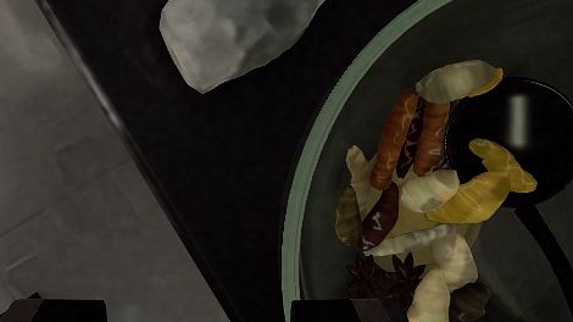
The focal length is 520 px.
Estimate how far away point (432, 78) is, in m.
0.243
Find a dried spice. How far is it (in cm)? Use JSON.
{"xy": [348, 200], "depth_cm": 24.4}
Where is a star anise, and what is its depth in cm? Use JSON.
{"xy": [402, 287], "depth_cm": 25.6}
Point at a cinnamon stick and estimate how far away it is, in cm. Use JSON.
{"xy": [434, 134], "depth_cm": 24.9}
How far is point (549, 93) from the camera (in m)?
0.240
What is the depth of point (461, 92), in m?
0.239
